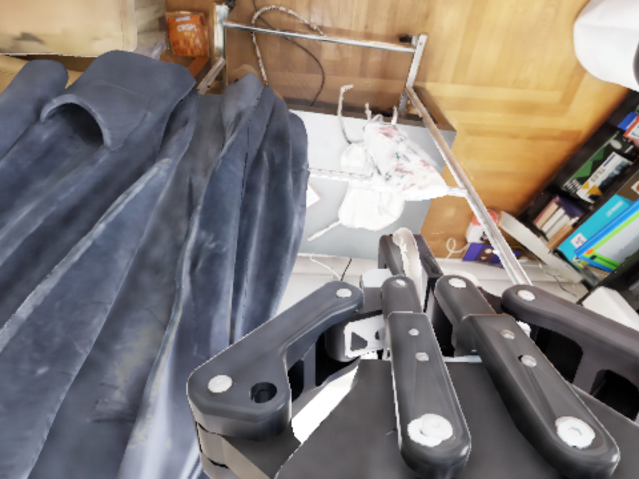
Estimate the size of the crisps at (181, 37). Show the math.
Physical span ≈ 13.3 cm
Endpoints: (169, 38), (204, 36)
Apparent span = √((204 − 169)² + (38 − 36)²) = 35 px
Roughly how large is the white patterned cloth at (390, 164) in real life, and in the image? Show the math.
Physical span ≈ 20.2 cm
Endpoints: (364, 136), (422, 199)
Apparent span = √((422 − 364)² + (199 − 136)²) = 86 px
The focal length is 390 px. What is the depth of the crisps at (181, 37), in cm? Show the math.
Distance from the camera = focal length × physical span / apparent span = 390 × 13.3 / 35 = 148.2 cm
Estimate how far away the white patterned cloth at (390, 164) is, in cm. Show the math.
Distance from the camera = focal length × physical span / apparent span = 390 × 20.2 / 86 = 91.6 cm
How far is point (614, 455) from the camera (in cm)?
6.6
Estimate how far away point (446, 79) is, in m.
1.567
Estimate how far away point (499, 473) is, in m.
0.070
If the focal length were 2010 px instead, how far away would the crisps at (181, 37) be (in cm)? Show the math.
Distance from the camera = focal length × physical span / apparent span = 2010 × 13.3 / 35 = 763.8 cm
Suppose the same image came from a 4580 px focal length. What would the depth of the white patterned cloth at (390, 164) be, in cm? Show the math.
Distance from the camera = focal length × physical span / apparent span = 4580 × 20.2 / 86 = 1075.8 cm
